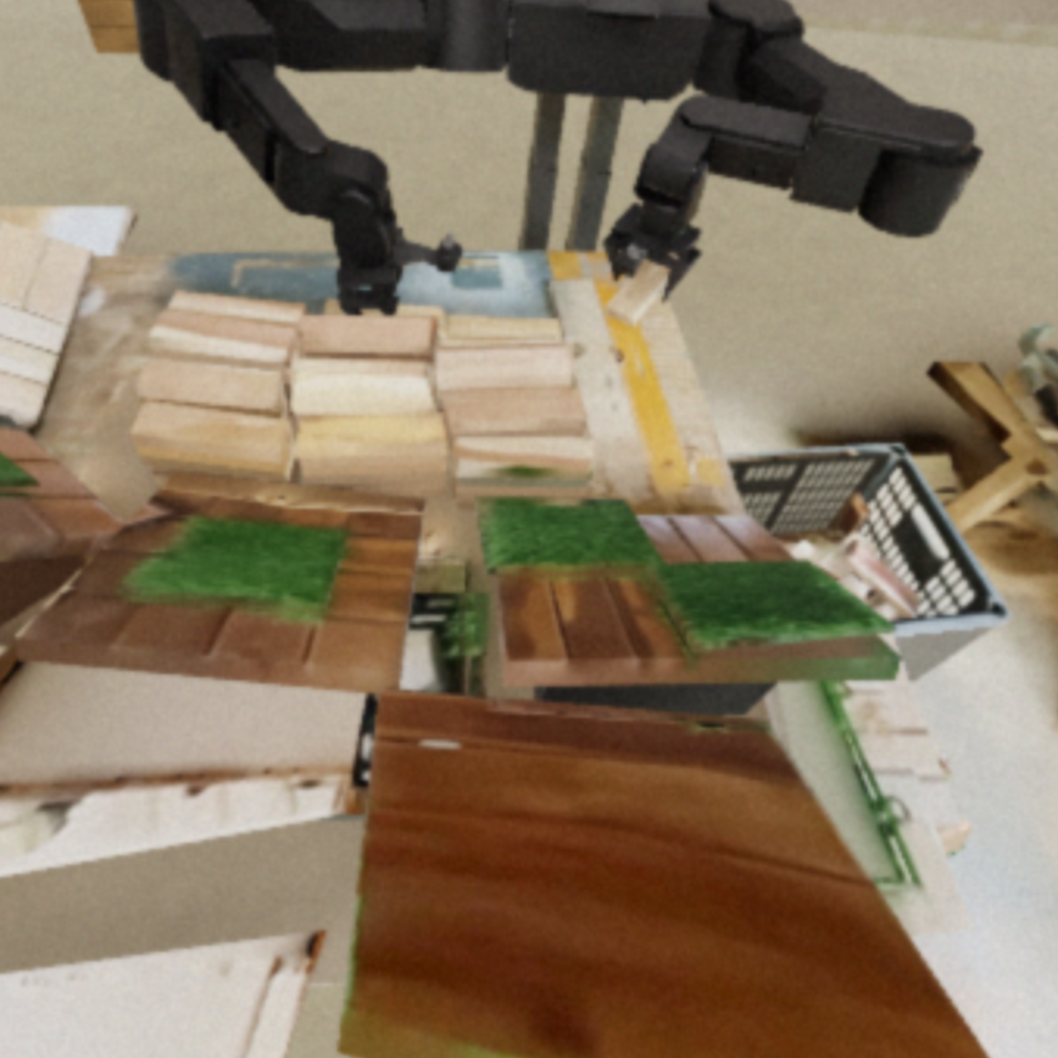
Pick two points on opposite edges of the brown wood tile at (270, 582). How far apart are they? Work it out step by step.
Real size ~ 26.9 cm
Edges: (84, 565), (411, 596)
Apparent size = sqrt((411 - 84)**2 + (596 - 565)**2) = 328 px
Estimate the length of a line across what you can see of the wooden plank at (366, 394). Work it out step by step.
Real size ~ 14.3 cm
Edges: (293, 392), (429, 396)
Apparent size = sqrt((429 - 293)**2 + (396 - 392)**2) = 136 px
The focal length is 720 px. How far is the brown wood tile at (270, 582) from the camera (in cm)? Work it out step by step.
Distance = focal length * real size / apparent size = 720 * 26.9 / 328 = 59.0 cm
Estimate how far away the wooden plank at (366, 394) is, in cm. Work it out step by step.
Distance = focal length * real size / apparent size = 720 * 14.3 / 136 = 75.7 cm
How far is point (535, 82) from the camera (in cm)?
100.7
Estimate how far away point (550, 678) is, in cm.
51.0
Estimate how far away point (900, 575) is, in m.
1.279
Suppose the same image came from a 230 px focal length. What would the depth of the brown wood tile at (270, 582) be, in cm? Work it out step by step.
Distance = focal length * real size / apparent size = 230 * 26.9 / 328 = 18.9 cm
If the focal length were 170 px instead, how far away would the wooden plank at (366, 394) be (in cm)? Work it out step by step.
Distance = focal length * real size / apparent size = 170 * 14.3 / 136 = 17.9 cm
